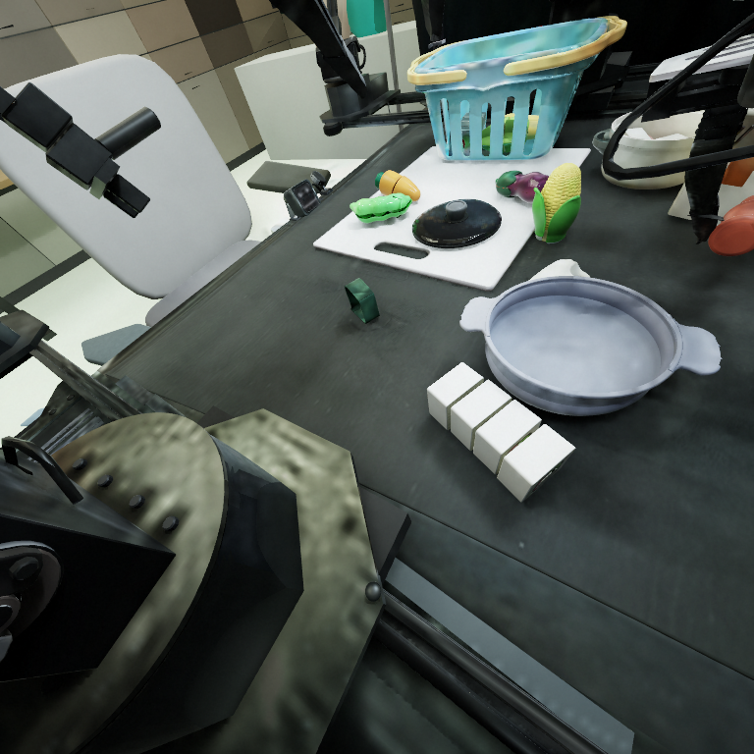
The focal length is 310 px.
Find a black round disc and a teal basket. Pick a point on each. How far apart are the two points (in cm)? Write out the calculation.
Black round disc: pixel (440, 224), depth ≈ 40.3 cm
Teal basket: pixel (453, 73), depth ≈ 42.3 cm
Difference in the image plane ≈ 22.0 cm
Depth difference = 42.3 − 40.3 = 2.0 cm
Straight-line distance = √(difference in the image plane² + depth difference²) = √(22.0² + 2.0²) = 22.1 cm
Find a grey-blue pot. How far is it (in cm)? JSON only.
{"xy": [569, 331], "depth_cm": 26.5}
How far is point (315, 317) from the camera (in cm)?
36.4
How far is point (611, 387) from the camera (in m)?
0.227
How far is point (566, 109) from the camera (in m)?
0.446
